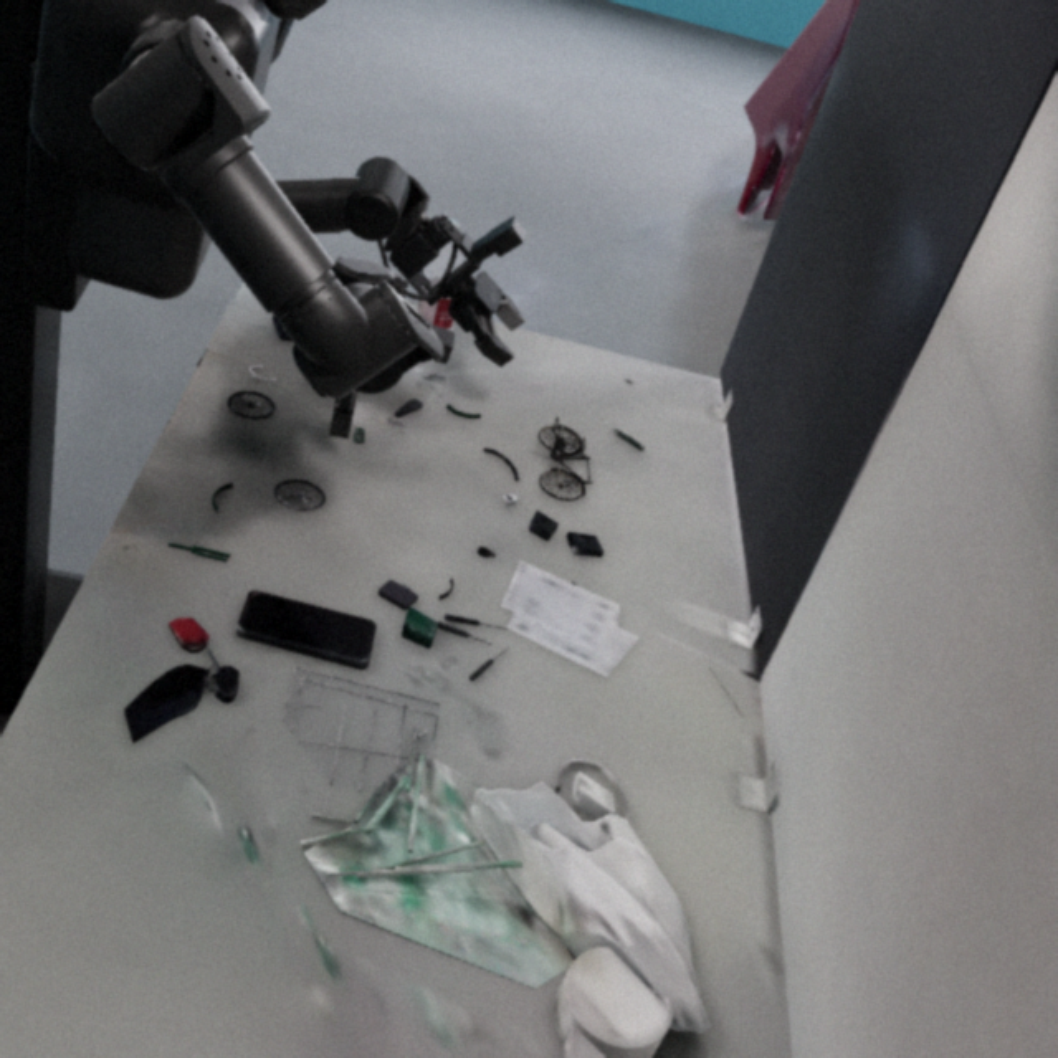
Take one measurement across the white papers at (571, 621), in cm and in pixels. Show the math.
Actual span ≈ 17.6 cm
Endpoints: (507, 589), (629, 650)
Span in the image = √((629 - 507)² + (650 - 589)²) = 136 px
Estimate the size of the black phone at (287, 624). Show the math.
Actual span ≈ 15.8 cm
Endpoints: (241, 612), (373, 646)
Span in the image = √((373 - 241)² + (646 - 612)²) = 136 px
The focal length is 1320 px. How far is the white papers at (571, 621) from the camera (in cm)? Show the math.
Distance = focal length × actual span / span in the image = 1320 × 17.6 / 136 = 170.8 cm
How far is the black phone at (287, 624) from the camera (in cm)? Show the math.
Distance = focal length × actual span / span in the image = 1320 × 15.8 / 136 = 153.4 cm
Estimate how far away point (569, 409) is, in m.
2.13
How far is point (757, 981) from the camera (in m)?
1.33
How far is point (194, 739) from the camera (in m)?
1.39
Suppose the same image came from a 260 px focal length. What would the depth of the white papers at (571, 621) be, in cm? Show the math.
Distance = focal length × actual span / span in the image = 260 × 17.6 / 136 = 33.6 cm
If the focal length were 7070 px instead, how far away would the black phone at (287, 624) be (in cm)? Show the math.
Distance = focal length × actual span / span in the image = 7070 × 15.8 / 136 = 821.4 cm
